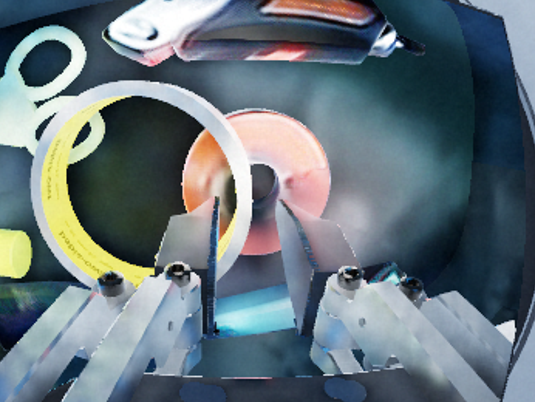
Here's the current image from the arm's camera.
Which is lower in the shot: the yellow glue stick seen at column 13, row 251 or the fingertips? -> The yellow glue stick seen at column 13, row 251.
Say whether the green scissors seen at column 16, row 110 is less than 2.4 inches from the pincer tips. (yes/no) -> No.
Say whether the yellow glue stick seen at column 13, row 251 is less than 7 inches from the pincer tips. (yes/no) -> Yes.
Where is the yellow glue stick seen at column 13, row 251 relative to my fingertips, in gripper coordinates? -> 4.5 inches to the left, then 1.1 inches down, then 0.3 inches forward.
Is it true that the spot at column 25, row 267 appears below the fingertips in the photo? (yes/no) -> Yes.
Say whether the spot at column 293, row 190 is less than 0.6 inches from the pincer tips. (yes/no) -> No.
